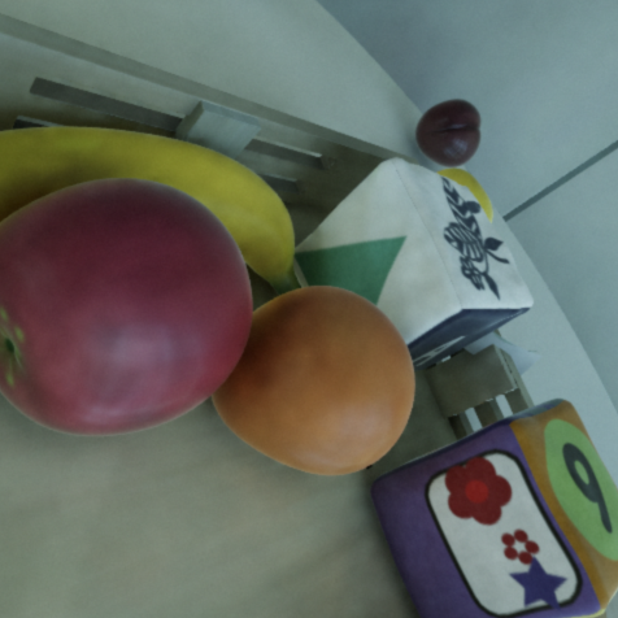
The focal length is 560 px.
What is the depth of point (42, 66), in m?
0.182
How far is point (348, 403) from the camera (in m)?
0.181
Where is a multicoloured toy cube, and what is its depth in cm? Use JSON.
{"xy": [553, 506], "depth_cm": 21.1}
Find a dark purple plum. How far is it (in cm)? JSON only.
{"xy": [455, 133], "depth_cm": 46.9}
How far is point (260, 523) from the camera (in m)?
0.215
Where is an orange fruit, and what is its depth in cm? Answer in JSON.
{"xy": [339, 373], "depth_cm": 18.1}
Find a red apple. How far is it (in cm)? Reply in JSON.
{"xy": [81, 307], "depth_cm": 13.2}
